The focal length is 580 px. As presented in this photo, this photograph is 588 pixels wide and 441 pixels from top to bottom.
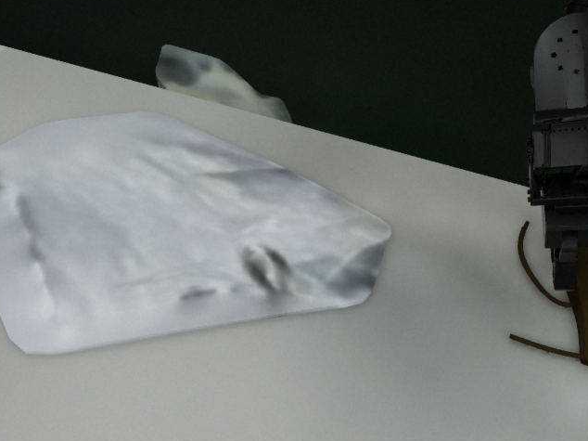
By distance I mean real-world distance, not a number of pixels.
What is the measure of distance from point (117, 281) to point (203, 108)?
1.463ft

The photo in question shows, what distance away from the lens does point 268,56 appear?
8.337ft

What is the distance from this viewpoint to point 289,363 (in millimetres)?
808

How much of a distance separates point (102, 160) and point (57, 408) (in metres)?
0.478

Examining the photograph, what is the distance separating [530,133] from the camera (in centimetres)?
212.7

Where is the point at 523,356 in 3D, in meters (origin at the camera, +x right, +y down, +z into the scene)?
(0.316, 0.188, 0.794)

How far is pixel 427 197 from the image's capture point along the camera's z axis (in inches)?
39.09

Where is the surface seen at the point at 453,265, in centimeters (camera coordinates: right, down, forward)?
(24.9, 7.1, 89.8)

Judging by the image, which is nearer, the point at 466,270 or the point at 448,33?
the point at 466,270

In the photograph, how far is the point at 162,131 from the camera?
3.702 ft

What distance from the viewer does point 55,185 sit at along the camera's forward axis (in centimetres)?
104.6

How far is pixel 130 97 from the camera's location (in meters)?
1.223

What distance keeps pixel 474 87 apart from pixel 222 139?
151.3cm

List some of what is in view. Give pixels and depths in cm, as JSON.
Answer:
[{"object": "plastic bag", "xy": [104, 198], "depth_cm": 101.6}]

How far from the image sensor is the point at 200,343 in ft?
2.748

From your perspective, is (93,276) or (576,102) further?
(93,276)

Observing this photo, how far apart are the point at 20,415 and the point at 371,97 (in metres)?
1.838

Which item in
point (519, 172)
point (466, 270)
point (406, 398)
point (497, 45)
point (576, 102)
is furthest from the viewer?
point (497, 45)
